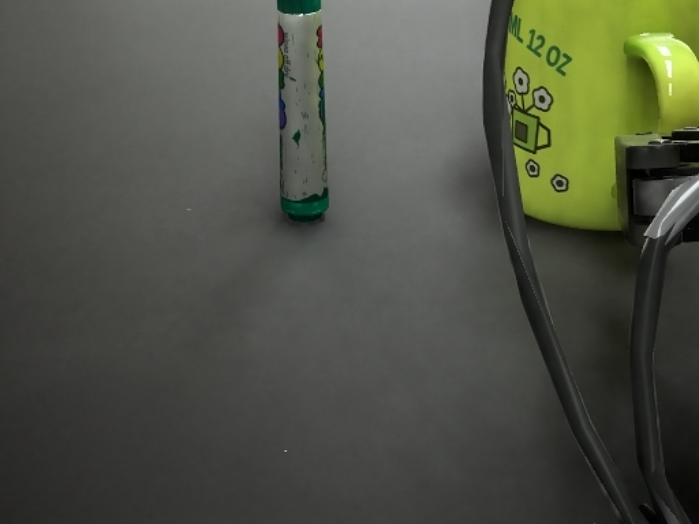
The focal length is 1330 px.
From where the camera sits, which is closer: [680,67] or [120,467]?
[120,467]

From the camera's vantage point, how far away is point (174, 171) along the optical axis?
0.590 m

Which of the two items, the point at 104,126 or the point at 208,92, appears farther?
the point at 208,92

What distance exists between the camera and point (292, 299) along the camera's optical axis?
47.9 cm

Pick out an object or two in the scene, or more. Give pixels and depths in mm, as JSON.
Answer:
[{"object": "green white marker pen", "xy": [298, 94], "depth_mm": 513}]

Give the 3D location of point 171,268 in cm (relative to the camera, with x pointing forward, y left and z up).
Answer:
(50.3, 6.8, -0.2)

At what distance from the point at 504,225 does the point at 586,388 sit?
17.6 centimetres

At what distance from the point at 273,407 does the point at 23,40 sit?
43.0 cm

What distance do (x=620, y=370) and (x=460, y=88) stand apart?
28.6 centimetres

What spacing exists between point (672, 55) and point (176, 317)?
199 millimetres

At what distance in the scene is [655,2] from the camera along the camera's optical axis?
19.07 inches

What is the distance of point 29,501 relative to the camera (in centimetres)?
37.2

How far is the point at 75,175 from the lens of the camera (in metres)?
0.586

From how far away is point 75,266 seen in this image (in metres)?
0.505

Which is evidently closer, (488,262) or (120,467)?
(120,467)

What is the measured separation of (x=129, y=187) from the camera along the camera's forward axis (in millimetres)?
573

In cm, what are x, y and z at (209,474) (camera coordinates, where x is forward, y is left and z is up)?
(38.3, 4.0, -6.1)

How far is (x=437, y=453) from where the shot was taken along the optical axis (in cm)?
39.2
